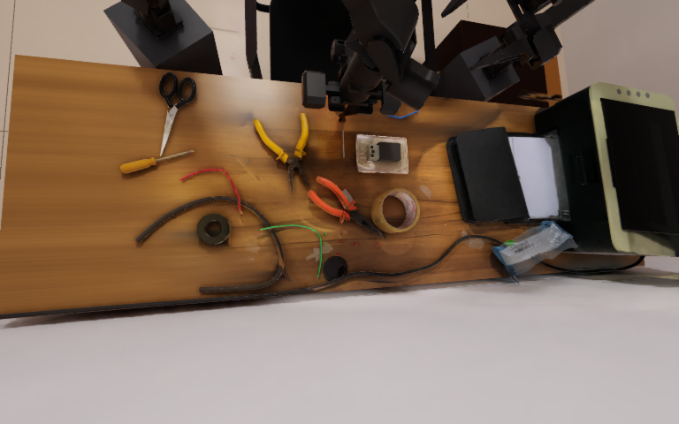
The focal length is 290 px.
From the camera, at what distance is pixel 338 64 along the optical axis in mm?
973

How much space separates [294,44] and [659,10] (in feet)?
6.120

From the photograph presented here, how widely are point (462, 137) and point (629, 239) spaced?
0.417m

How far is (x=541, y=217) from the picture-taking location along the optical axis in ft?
2.526

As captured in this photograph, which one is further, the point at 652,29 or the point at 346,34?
the point at 652,29

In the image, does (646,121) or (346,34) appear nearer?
(646,121)

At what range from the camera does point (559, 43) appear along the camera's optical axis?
0.382 m

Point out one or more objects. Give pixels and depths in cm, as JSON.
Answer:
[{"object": "yellow handled pliers", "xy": [284, 155], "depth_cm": 60.6}, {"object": "black desk cable grommet", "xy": [334, 271], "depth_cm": 62.3}, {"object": "black printer", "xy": [627, 200], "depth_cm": 65.2}, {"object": "thick black cable", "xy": [247, 288], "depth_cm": 56.8}]

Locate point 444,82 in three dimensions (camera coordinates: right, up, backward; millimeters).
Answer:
(310, 383, -872)

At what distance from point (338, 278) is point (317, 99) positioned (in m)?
0.349

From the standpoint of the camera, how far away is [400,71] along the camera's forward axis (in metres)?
0.418

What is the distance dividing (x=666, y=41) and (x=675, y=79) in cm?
20.7

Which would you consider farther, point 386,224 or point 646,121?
point 646,121

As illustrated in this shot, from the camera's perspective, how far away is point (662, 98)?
727 mm

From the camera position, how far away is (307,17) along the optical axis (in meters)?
0.964

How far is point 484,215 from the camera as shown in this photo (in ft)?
2.283

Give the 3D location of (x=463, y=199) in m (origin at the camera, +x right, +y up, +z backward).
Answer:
(0.299, 0.031, -0.710)

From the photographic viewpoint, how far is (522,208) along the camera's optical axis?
724 millimetres
